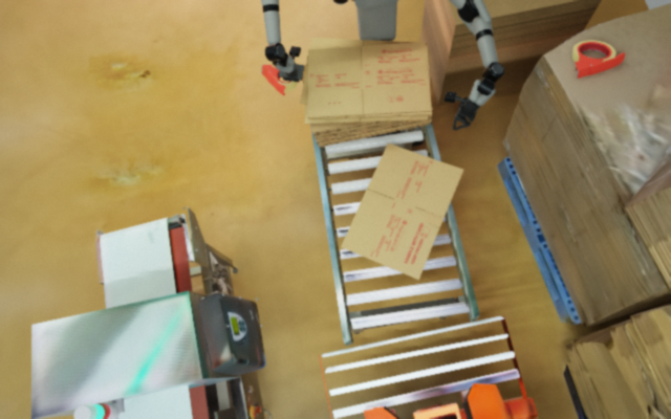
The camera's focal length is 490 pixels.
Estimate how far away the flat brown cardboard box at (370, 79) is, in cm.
216.4
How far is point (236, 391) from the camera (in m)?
2.241
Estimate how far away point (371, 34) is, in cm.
221.2
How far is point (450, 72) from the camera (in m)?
2.812
